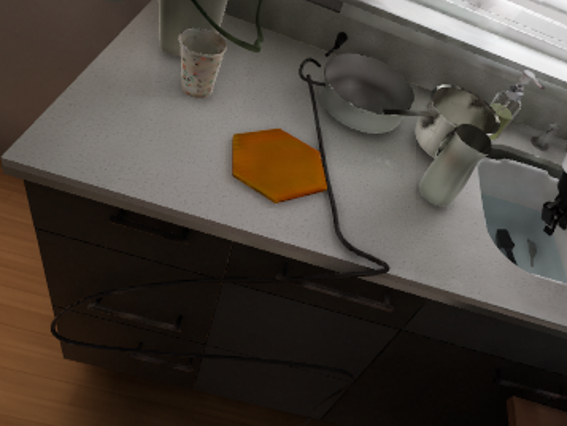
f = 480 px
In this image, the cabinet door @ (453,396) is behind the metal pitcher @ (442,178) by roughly 27 centimeters.
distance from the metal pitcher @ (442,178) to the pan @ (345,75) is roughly 41 centimeters
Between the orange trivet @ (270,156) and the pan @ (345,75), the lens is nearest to the orange trivet.
